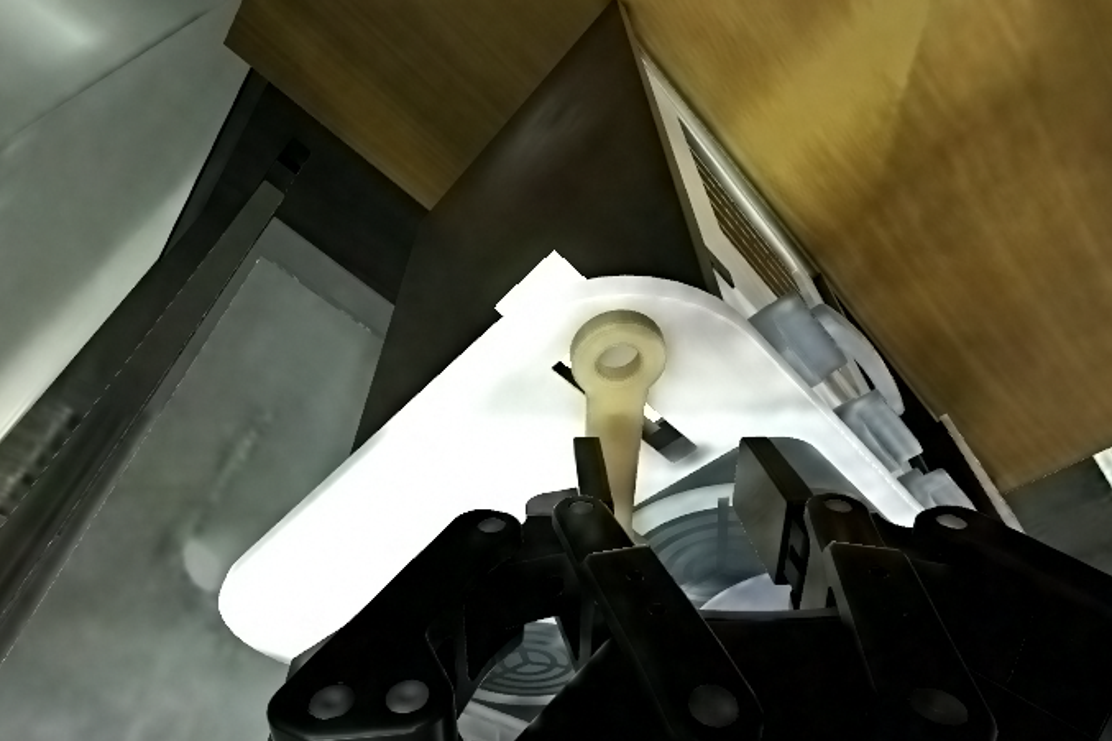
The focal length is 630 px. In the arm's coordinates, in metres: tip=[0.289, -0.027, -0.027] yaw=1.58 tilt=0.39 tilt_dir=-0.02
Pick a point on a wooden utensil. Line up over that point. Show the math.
Wooden utensil: pixel (621, 396)
Spot straight below the gripper: (649, 374)
Error right in the picture ≈ -0.009 m
Error up in the picture ≈ 0.000 m
Picture right, in the arm's axes = (cos(yaw), sin(yaw)) = (cos(1.58), sin(1.58)) = (-0.009, 1.000)
Picture up, in the arm's axes = (-sin(yaw), cos(yaw)) = (-1.000, -0.009)
Move = error right * picture right + error up * picture up = -0.009 * (-0.009, 1.000) + 0.000 * (-1.000, -0.009) = (0.000, -0.009) m
Target = tip + move = (0.289, -0.027) + (0.000, -0.009) = (0.289, -0.036) m
Length of the move = sqrt(0.000^2 + (-0.009)^2) = 0.009 m
Lined up before moving (within 0.02 m)? 0.009 < 0.02, so yes
